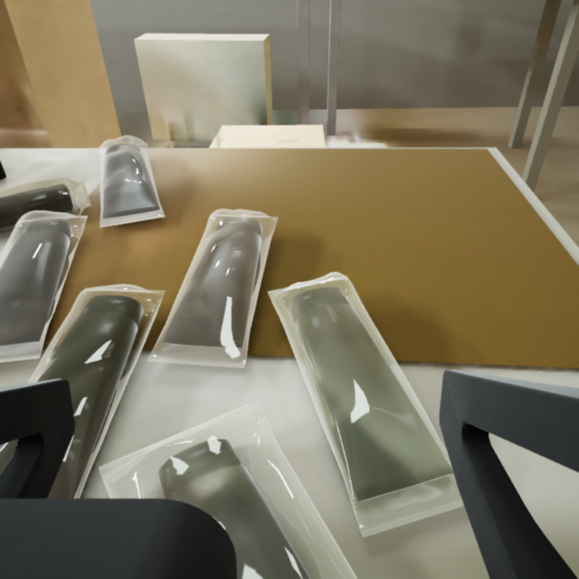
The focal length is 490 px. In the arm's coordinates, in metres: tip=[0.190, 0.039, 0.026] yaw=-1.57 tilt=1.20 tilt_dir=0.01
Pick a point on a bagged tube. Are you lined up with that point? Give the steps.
Bagged tube: pixel (386, 492)
Going straight down, the gripper lands: below the picture
Error right in the picture ~ 0.051 m
Error up in the picture ~ 0.045 m
Picture right, in the arm's axes = (cos(yaw), sin(yaw)) = (cos(-1.57), sin(-1.57)) = (0.001, -1.000)
Picture up, in the arm's axes = (-sin(yaw), cos(yaw)) = (1.000, 0.001)
Move = error right * picture right + error up * picture up = 0.051 * (0.001, -1.000) + 0.045 * (1.000, 0.001) = (0.045, -0.051) m
New position = tip + move = (0.190, 0.039) + (0.045, -0.051) = (0.235, -0.012) m
Length of the move = sqrt(0.045**2 + (-0.051)**2) = 0.068 m
Lined up (within 0.02 m)? 0.068 >= 0.02, so no
